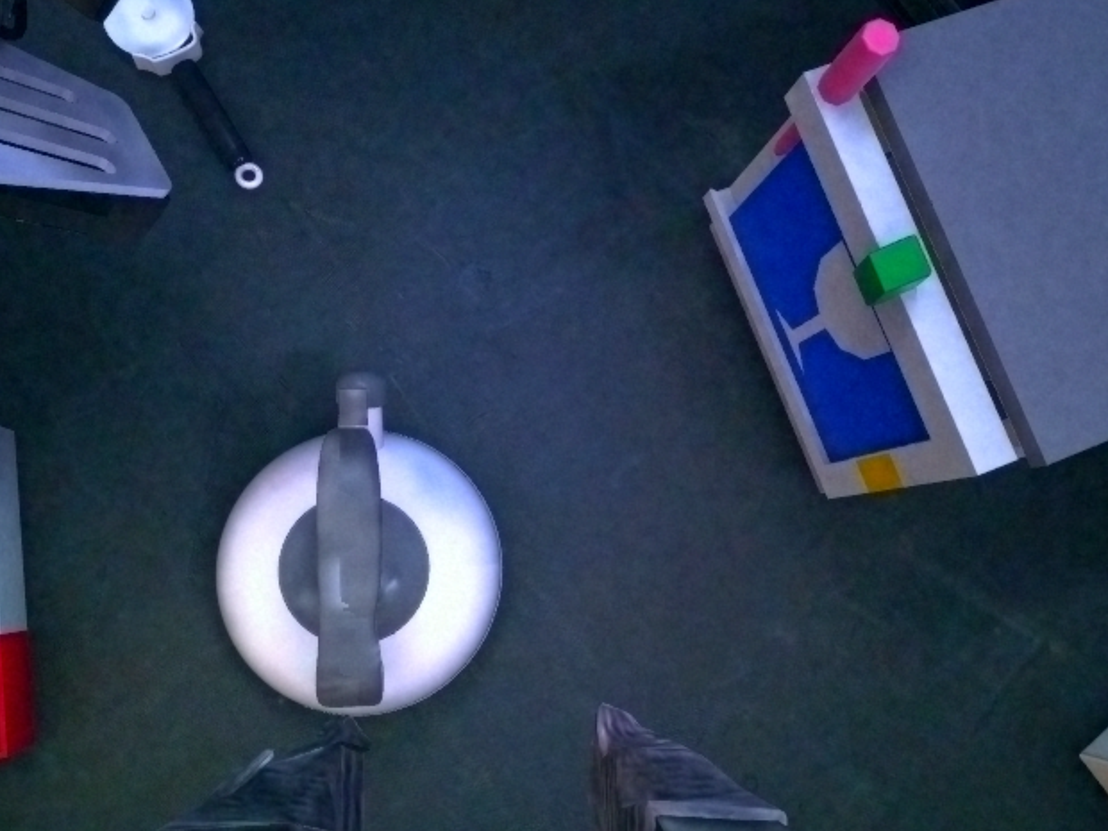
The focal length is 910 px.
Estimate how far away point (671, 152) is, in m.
0.459
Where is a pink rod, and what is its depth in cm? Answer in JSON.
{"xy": [835, 83], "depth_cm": 29.8}
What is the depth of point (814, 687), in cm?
43.0
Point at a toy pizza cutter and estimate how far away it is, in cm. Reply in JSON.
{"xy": [147, 18], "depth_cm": 42.9}
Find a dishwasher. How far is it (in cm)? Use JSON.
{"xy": [1067, 152], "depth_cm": 30.6}
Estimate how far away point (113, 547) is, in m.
0.407
